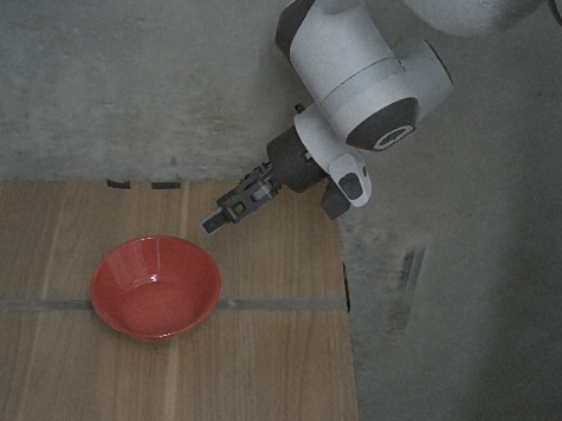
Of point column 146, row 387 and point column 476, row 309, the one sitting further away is point column 476, row 309.
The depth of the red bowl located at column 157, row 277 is 112.7 centimeters.
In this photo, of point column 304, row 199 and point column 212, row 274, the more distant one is point column 304, row 199.
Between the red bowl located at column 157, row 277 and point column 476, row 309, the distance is 62.7 centimeters.
